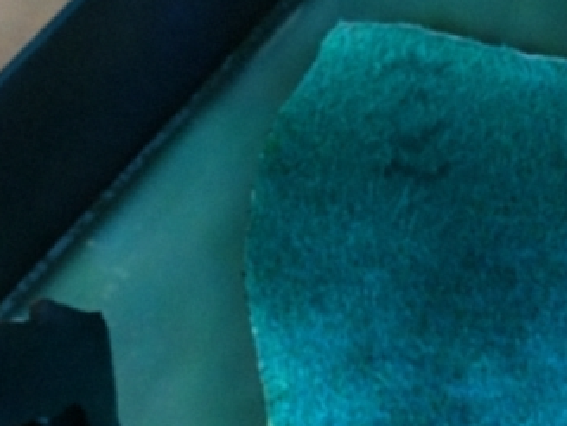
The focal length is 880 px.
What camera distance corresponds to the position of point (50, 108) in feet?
0.491

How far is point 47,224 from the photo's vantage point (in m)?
0.166

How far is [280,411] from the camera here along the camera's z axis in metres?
0.137

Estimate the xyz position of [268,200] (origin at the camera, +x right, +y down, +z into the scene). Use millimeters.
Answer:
(-2, -2, 142)

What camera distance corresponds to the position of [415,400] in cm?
12.9

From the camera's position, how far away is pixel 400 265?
13.3 centimetres

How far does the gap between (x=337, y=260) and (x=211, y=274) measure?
0.035 meters

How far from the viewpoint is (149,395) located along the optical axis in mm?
161

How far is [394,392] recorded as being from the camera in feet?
0.426

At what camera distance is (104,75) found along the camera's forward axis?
153 mm

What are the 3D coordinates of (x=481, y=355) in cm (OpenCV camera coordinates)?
(2.9, 2.1, 12.8)

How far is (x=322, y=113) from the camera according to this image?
142 mm

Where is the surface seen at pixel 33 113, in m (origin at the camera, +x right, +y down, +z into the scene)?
(-0.037, -0.016, 0.148)
